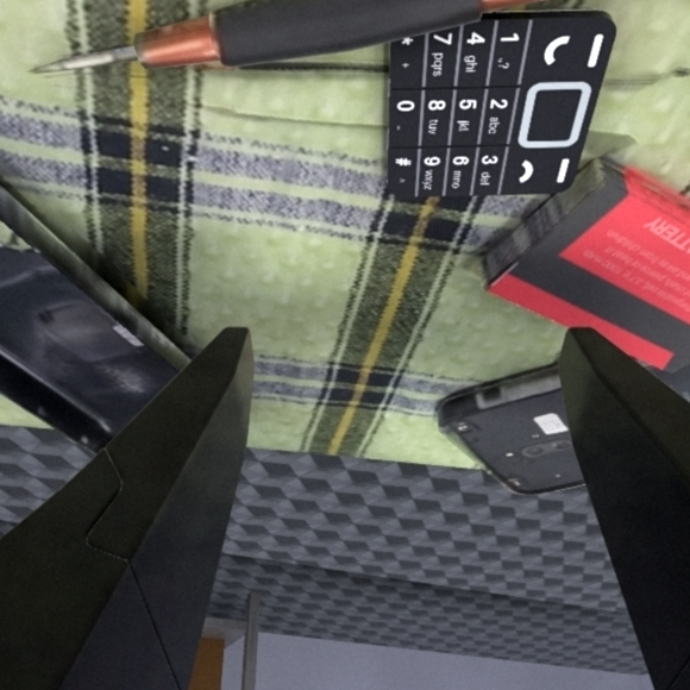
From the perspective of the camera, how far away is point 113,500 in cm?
8.6

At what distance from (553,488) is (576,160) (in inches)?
6.73

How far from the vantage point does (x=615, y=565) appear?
0.368 feet

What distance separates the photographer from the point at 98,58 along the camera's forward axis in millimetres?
135

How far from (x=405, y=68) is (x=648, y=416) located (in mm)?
80

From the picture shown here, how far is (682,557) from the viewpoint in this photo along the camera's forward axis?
9.2 centimetres

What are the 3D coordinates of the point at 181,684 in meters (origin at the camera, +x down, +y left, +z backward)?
(0.043, 0.021, -0.102)

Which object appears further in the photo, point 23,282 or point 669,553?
point 23,282

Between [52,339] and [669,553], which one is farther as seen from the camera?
[52,339]

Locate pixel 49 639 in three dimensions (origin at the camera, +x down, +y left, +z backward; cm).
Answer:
(2.5, 2.5, -6.9)

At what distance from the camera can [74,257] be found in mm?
184

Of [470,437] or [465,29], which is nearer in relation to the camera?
[465,29]

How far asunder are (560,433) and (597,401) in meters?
0.157

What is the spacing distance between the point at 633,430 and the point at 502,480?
0.650 ft

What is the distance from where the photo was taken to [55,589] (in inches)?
2.92

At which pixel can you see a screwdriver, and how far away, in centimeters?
[313, 13], 12.3 centimeters

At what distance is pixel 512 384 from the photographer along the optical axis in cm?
24.5

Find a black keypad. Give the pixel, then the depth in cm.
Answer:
[540,86], 14.4 cm

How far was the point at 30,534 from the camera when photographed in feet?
0.265
